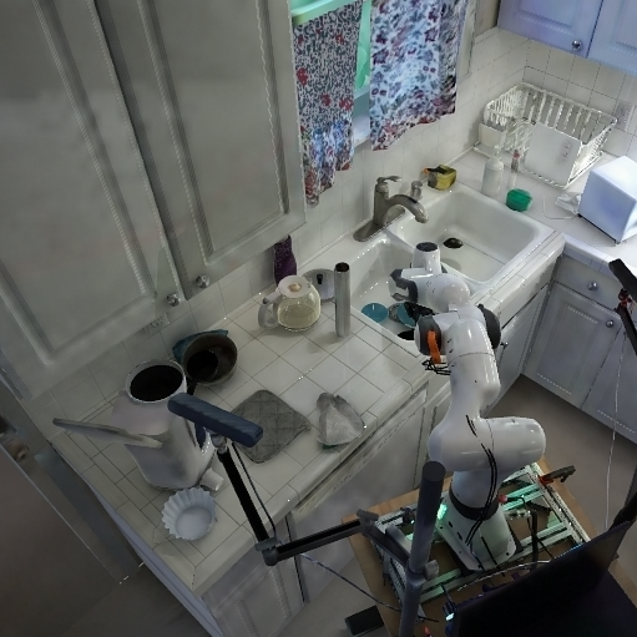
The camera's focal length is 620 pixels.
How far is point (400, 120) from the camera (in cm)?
207.2
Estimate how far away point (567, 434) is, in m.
2.824
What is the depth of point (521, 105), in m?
2.745
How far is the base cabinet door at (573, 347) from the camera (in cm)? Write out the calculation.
Actual size ≈ 30.5 cm
Opposite edges: (537, 330), (603, 361)
Size in pixels = √((603 − 537)² + (361 − 330)²) = 73 px
Distance from the camera = focal length × actual size / size in pixels = 620 × 30.5 / 73 = 259.0 cm
